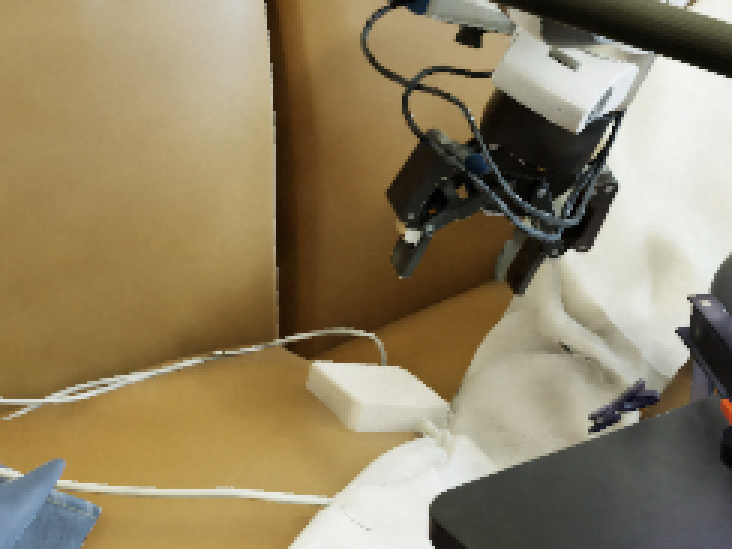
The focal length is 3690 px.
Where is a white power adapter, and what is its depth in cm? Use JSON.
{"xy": [403, 391], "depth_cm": 247.7}
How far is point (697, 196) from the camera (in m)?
2.570
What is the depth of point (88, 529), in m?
2.328
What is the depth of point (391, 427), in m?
2.458
